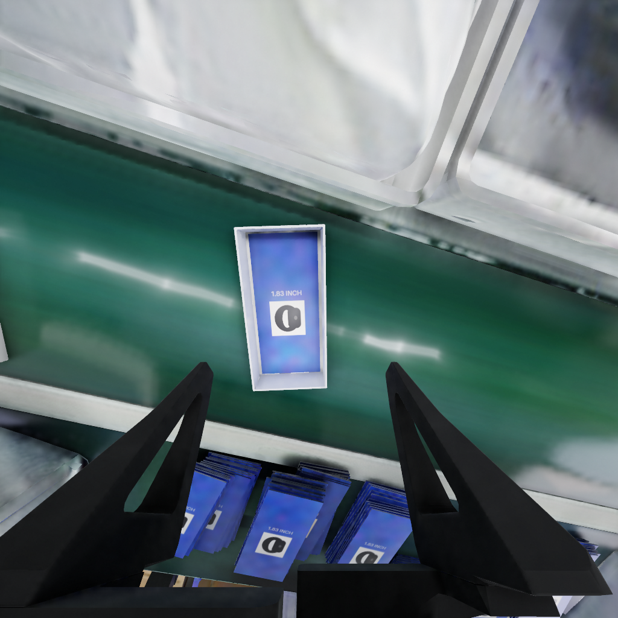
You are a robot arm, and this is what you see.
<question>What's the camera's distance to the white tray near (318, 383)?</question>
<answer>207mm</answer>
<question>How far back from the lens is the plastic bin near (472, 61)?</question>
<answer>113mm</answer>
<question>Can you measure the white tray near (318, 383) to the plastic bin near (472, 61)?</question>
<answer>234mm</answer>
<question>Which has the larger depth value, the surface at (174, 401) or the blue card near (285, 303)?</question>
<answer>the blue card near (285, 303)</answer>
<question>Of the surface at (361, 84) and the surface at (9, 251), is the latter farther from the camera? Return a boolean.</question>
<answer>true</answer>
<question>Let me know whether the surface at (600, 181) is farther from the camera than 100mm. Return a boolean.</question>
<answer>true</answer>
